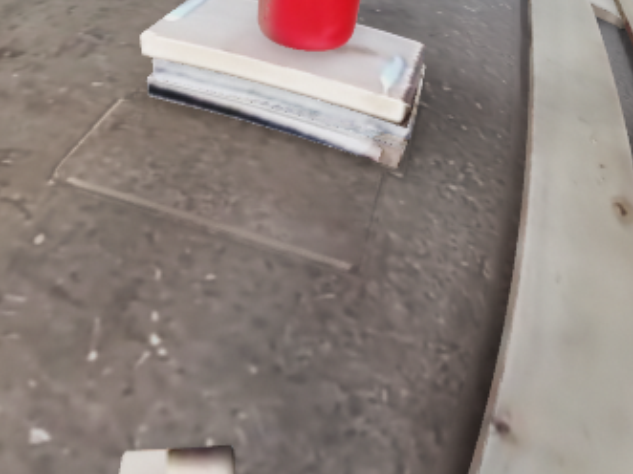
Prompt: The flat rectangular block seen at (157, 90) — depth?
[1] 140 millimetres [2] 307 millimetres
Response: 2

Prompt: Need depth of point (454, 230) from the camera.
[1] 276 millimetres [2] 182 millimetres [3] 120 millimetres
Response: 1

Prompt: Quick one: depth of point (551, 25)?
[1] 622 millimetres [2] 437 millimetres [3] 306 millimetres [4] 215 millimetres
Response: 2

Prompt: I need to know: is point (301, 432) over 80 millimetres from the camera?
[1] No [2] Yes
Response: 2

